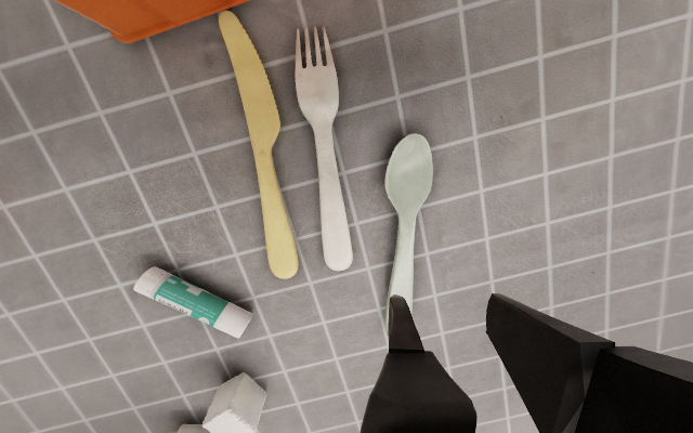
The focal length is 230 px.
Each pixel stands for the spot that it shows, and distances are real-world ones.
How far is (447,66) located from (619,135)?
13.5 centimetres

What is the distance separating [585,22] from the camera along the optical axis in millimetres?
146

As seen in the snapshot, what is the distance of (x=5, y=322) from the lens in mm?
185

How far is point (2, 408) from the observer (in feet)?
0.674

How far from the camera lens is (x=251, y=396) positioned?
19.2cm

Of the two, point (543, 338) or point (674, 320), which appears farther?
point (674, 320)

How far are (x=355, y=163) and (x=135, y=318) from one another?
0.708 ft

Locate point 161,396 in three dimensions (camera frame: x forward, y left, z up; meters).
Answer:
(0.208, 0.166, -0.162)

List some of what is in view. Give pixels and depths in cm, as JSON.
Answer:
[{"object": "white cube", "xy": [239, 407], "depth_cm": 17.8}, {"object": "white fork", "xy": [325, 91], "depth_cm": 13.8}, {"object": "yellow knife", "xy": [261, 119], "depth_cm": 15.0}, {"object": "green spoon", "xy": [403, 185], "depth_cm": 16.3}]

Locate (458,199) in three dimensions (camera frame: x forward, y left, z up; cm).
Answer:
(17.2, -8.3, 1.2)

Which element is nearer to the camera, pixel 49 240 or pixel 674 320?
pixel 49 240

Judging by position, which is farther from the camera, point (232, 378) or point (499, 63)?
point (232, 378)

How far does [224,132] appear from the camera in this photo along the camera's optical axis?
15.5cm

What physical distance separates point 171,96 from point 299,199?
10.4 cm

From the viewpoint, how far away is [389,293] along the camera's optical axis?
7.10 inches

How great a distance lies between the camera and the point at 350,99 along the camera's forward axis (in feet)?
0.501

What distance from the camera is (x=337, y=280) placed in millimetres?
185

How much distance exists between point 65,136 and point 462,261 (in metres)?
0.294
